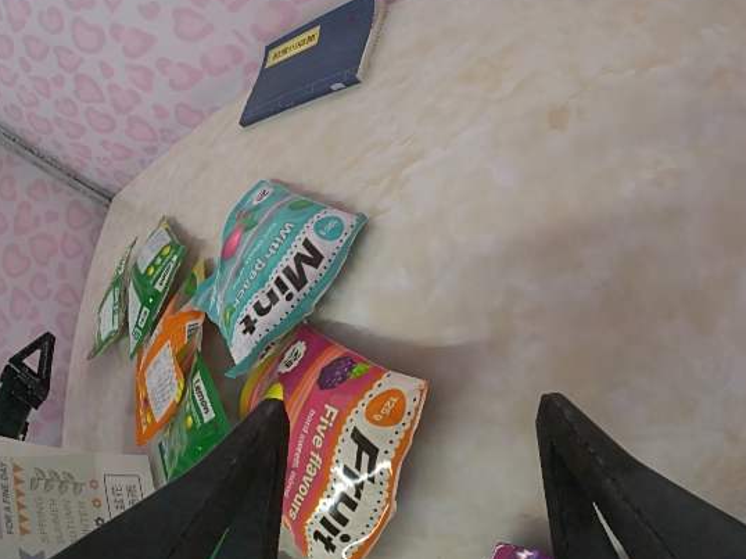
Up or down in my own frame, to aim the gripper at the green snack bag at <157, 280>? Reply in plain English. The gripper should go down.
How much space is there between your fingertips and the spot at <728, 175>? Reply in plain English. My estimate: 195 millimeters.
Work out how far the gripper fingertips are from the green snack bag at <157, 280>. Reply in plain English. That's about 362 millimeters.
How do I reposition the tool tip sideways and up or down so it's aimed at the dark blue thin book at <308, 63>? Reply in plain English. 105 millimeters left and 80 millimeters up.
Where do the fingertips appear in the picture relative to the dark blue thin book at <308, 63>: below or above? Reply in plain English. The fingertips appear below the dark blue thin book at <308, 63> in the picture.
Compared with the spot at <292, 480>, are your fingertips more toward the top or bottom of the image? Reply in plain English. The fingertips are nearer the top of the image than the spot at <292, 480>.
